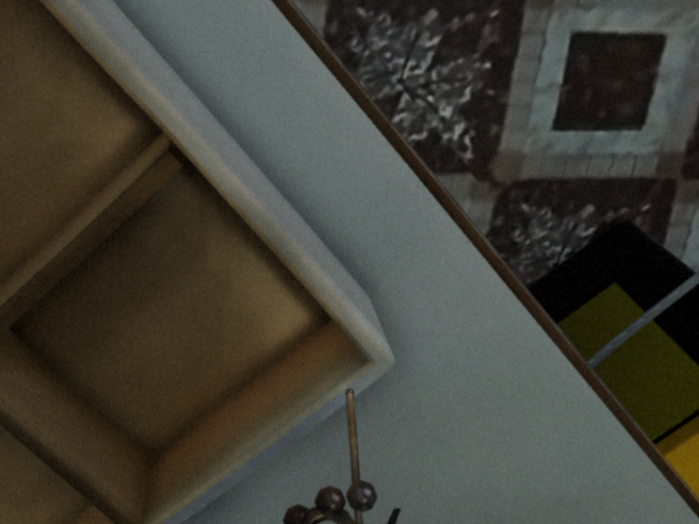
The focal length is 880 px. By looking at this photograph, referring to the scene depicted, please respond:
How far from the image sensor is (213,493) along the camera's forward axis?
13.7cm

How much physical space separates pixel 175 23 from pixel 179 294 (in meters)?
0.044

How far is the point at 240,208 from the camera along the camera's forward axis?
4.73 inches

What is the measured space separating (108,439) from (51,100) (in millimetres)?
58

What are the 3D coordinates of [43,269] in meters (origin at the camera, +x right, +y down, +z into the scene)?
(-0.043, 0.001, 0.121)

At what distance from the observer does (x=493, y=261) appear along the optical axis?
15.4 centimetres

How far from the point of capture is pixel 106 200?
0.125m

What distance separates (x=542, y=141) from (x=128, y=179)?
850mm

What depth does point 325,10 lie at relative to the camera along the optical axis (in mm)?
858

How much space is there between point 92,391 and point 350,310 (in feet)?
0.171

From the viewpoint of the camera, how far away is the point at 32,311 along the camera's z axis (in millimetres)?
143

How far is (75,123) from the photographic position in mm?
133

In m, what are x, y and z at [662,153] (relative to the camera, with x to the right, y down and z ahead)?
(0.328, -0.114, 0.955)

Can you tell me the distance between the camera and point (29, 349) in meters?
0.145

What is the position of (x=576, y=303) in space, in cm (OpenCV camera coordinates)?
(22.6, 4.1, 90.2)

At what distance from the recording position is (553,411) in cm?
16.7

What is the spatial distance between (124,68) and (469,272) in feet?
0.233

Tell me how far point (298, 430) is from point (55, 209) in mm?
52
